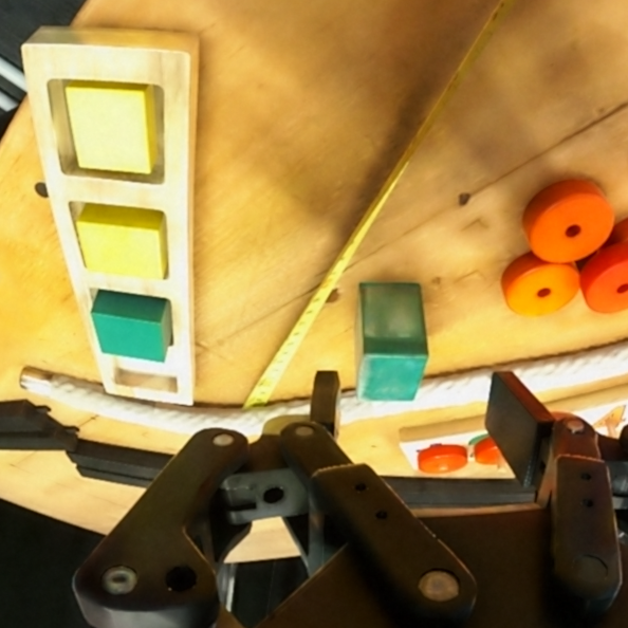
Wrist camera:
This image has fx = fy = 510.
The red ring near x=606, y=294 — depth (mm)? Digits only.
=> 195
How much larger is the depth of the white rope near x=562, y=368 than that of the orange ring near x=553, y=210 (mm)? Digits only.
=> 88
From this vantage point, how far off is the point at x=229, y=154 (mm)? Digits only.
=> 170
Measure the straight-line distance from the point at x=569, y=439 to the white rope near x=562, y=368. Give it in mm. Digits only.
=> 166
